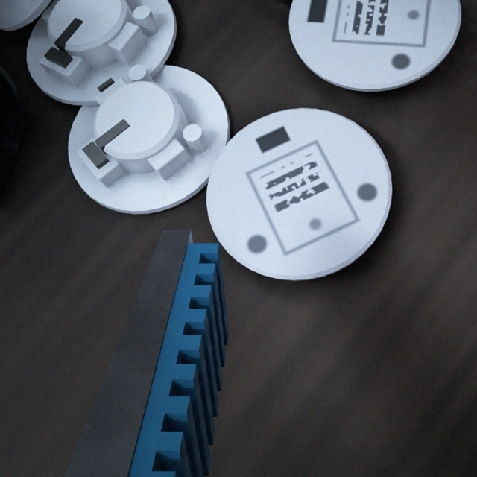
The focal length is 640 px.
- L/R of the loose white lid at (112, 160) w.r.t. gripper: Left
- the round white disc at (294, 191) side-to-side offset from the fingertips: Left: 1.6 centimeters
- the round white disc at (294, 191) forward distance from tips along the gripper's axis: 4.7 centimeters
